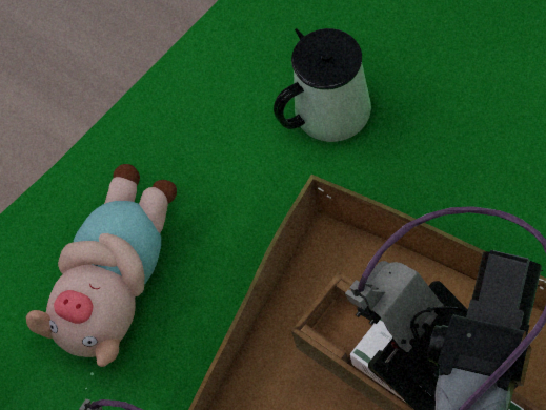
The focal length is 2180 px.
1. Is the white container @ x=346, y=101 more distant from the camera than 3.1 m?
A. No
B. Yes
A. No
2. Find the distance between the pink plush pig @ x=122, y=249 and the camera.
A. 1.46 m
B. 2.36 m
B. 2.36 m
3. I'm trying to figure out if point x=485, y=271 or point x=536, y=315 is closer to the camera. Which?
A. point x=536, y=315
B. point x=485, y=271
B. point x=485, y=271
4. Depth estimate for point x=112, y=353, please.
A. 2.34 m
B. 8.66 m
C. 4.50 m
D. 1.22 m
A. 2.34 m
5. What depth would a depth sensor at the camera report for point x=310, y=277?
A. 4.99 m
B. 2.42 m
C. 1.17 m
B. 2.42 m
